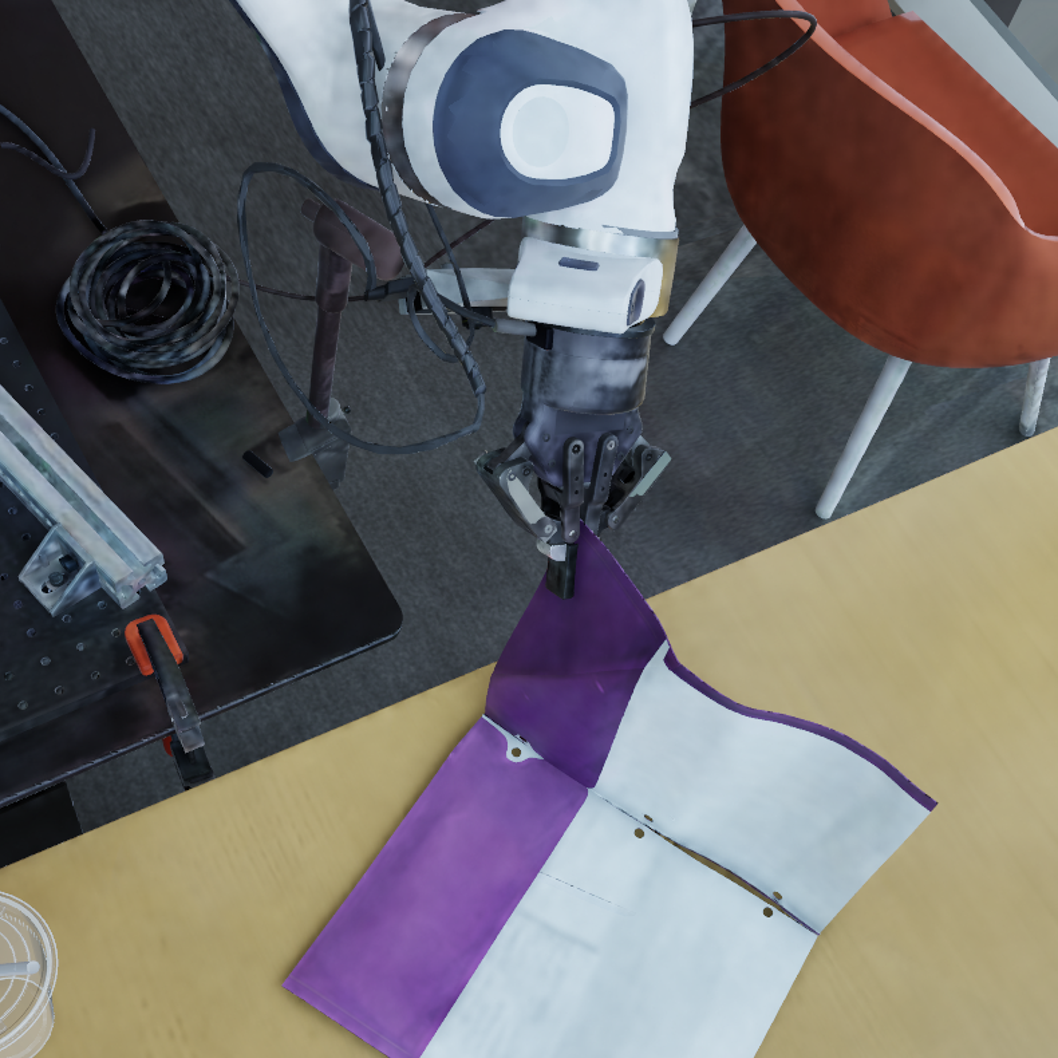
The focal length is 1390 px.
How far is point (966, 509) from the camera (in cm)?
122.0
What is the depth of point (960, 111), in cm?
190.7
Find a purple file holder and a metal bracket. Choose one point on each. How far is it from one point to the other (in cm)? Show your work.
Purple file holder: at (655, 983), depth ≈ 96.2 cm
Metal bracket: at (63, 556), depth ≈ 98.9 cm
Difference in the image plane ≈ 51.6 cm
Depth difference = 98.9 - 96.2 = 2.7 cm
Straight-line distance = sqrt(difference in the image plane^2 + depth difference^2) = sqrt(51.6^2 + 2.7^2) = 51.7 cm
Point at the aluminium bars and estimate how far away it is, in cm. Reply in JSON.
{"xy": [129, 561], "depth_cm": 99.4}
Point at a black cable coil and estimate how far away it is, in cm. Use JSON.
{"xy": [86, 280], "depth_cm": 112.3}
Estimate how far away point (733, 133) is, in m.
1.773
